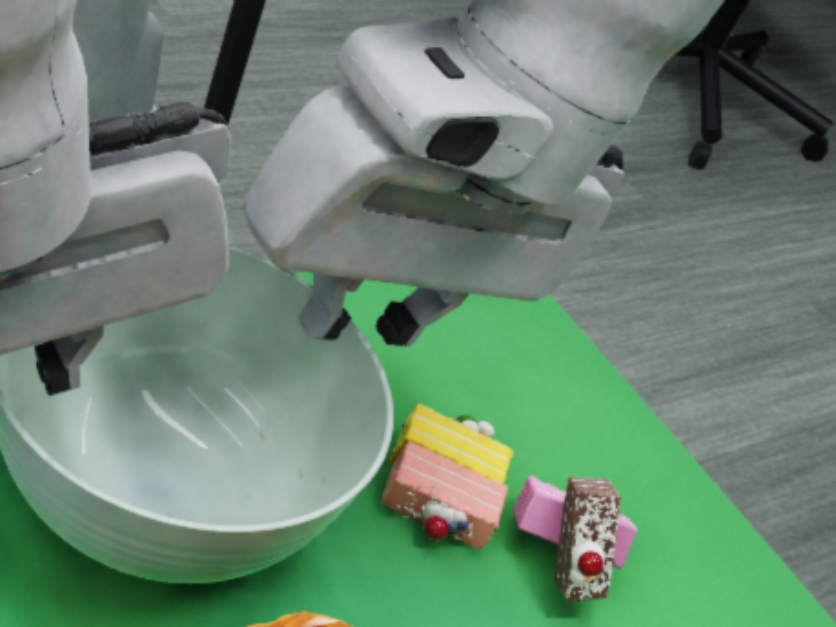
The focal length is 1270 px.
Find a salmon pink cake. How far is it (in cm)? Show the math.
Pixel: (438, 480)
Edges: (390, 475), (498, 526)
Apparent size = sqrt((498 - 390)**2 + (526 - 475)**2) = 119 px
Real size ~ 6.6 cm
Distance = focal length * real size / apparent size = 1270 * 6.6 / 119 = 70.4 cm
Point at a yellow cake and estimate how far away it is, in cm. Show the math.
Pixel: (443, 431)
Edges: (401, 433), (511, 452)
Apparent size = sqrt((511 - 401)**2 + (452 - 433)**2) = 112 px
Real size ~ 6.7 cm
Distance = focal length * real size / apparent size = 1270 * 6.7 / 112 = 76.0 cm
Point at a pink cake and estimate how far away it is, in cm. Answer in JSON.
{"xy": [529, 509], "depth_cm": 71.3}
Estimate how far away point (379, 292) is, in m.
0.859
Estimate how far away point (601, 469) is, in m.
0.802
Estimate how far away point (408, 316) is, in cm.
66.2
